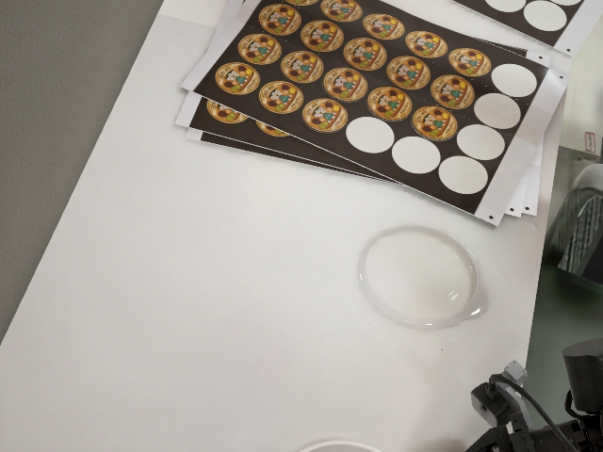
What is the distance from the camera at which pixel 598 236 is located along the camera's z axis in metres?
1.977

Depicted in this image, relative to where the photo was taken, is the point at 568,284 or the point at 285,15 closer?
the point at 285,15

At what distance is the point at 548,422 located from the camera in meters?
1.126

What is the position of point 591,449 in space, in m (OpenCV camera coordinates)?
(0.286, 0.221, 1.173)

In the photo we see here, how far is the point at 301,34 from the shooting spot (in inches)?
65.15

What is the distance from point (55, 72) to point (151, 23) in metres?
0.404

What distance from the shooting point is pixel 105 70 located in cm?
145.7

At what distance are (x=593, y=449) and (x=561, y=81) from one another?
64.4cm

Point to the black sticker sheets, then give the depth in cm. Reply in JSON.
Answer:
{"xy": [195, 111], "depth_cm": 154.7}

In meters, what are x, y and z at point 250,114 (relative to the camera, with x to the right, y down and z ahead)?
(-0.067, -0.146, 1.553)

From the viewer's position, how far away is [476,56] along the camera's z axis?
5.473ft

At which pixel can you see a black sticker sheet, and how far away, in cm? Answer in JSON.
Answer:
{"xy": [221, 140], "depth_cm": 152.5}

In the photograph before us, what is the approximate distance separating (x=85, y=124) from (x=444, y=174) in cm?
45.7

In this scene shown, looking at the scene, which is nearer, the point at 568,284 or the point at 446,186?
the point at 446,186

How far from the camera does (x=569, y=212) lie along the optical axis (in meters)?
1.696

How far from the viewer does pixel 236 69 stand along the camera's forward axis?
1.599 meters

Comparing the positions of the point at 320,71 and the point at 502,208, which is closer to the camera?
the point at 502,208

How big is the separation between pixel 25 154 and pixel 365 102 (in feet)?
1.729

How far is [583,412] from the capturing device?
1688mm

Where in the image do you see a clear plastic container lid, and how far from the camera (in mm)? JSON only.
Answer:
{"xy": [407, 287], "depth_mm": 1409}
